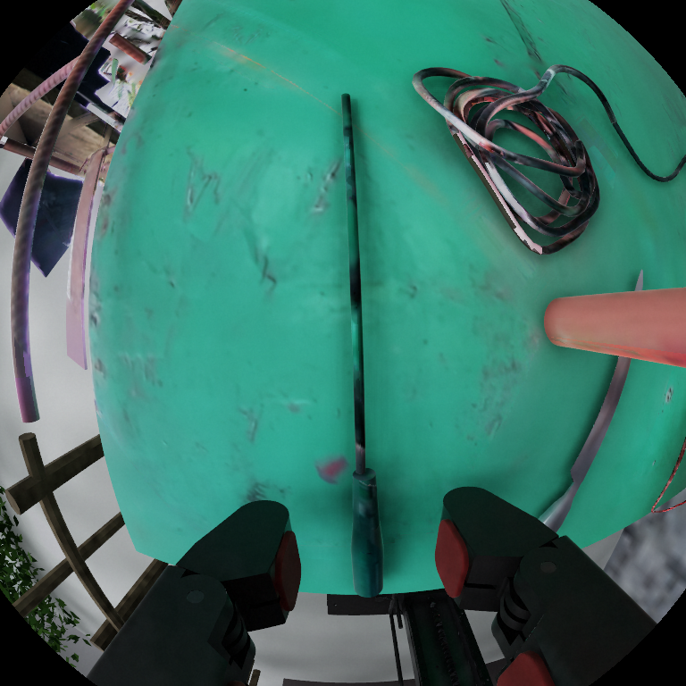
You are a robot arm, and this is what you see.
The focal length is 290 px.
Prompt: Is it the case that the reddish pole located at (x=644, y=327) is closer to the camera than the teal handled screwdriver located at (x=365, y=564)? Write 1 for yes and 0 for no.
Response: 1

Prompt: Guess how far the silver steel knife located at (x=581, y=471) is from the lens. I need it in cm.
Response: 13.2 centimetres

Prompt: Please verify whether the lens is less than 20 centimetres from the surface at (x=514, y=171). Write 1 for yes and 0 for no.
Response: 1

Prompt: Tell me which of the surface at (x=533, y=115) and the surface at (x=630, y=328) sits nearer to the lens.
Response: The surface at (x=630, y=328)

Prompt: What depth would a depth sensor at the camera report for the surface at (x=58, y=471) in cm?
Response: 32.6 centimetres

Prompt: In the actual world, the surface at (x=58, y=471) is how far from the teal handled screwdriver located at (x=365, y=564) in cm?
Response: 60.8 centimetres

